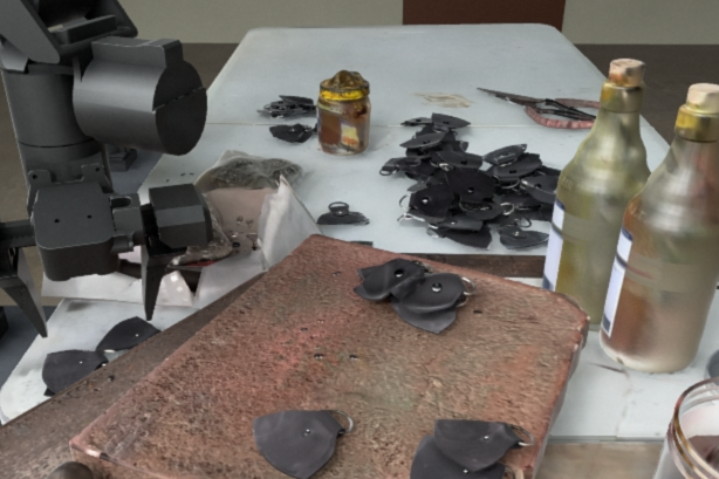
[INFO] distance the corked glass bottle at column 644, row 327 to the small glass jar at column 341, row 132: 57.3 cm
[INFO] width of the small glass jar at column 341, row 132 in scene: 7.4 cm
[INFO] the corked glass bottle at column 644, row 327 distance from viewpoint: 61.4 cm
